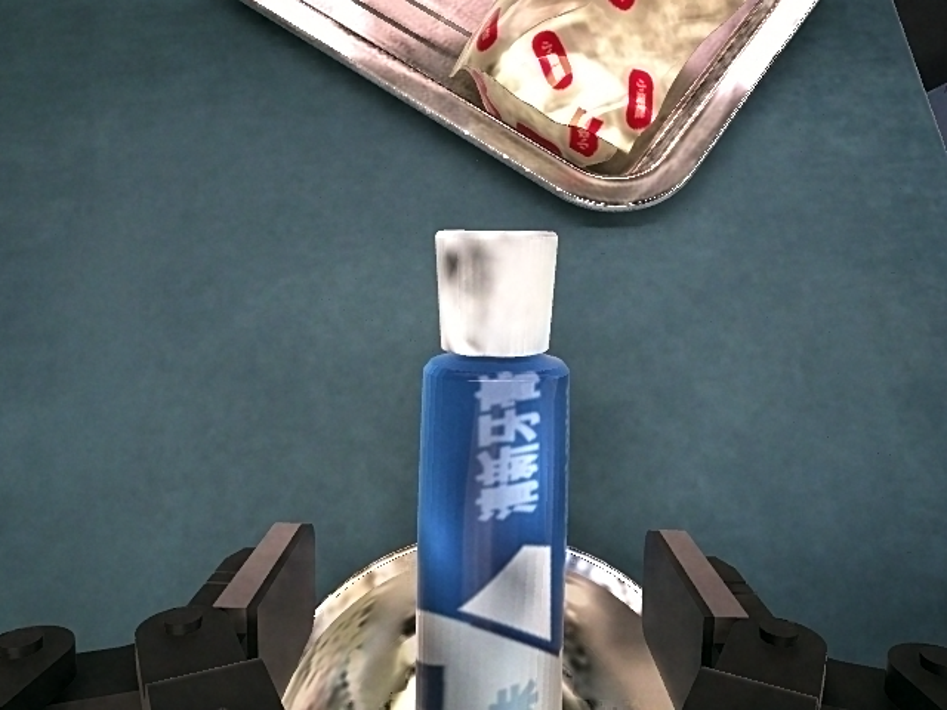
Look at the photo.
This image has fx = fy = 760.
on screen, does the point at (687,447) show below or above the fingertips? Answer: Above
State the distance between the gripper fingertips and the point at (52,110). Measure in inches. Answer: Approx. 10.8 in
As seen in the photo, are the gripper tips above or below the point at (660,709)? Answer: Above
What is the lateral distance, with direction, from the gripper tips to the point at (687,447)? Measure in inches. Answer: 2.8 in to the right
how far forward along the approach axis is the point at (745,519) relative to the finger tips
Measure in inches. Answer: Approx. 4.1 in
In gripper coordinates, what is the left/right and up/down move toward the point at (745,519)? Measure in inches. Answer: 3.5 in to the right; 1.1 in down
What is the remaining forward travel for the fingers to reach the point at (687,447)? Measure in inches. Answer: Approx. 4.6 in
